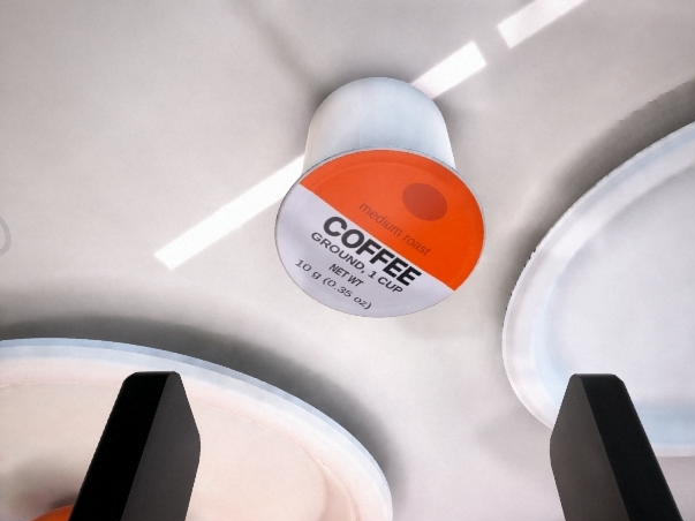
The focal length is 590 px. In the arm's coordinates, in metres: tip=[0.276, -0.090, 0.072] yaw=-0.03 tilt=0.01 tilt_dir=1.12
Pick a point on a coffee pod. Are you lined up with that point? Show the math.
Coffee pod: pixel (391, 228)
Spot straight below the gripper: (371, 238)
Offset right in the image ≈ 0.004 m
Offset up in the image ≈ 0.003 m
Image right, in the arm's axes = (cos(yaw), sin(yaw)) = (cos(-0.03), sin(-0.03)) = (1.000, -0.030)
Image up, in the arm's axes = (-sin(yaw), cos(yaw)) = (0.030, 1.000)
Move = offset right · image right + offset up · image up = 0.004 · (1.000, -0.030) + 0.003 · (0.030, 1.000) = (0.004, 0.003) m
New position = tip + move = (0.276, -0.090) + (0.004, 0.003) = (0.280, -0.087) m
Distance to move = √(0.004² + 0.003²) = 0.005 m
Lined up (within 0.02 m)? 0.005 < 0.02, so yes
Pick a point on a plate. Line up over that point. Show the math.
Plate: pixel (90, 344)
Spot straight below the gripper: (371, 238)
Offset right in the image ≈ -0.090 m
Offset up in the image ≈ -0.063 m
Image right, in the arm's axes = (cos(yaw), sin(yaw)) = (cos(-0.03), sin(-0.03)) = (1.000, -0.030)
Image up, in the arm's axes = (-sin(yaw), cos(yaw)) = (0.030, 1.000)
Move = offset right · image right + offset up · image up = -0.090 · (1.000, -0.030) + (-0.063) · (0.030, 1.000) = (-0.092, -0.060) m
New position = tip + move = (0.276, -0.090) + (-0.092, -0.060) = (0.184, -0.150) m
Distance to move = √((-0.092)² + (-0.060)²) = 0.110 m
Lined up to begin with (within 0.02 m)? 0.110 ≥ 0.02, so no
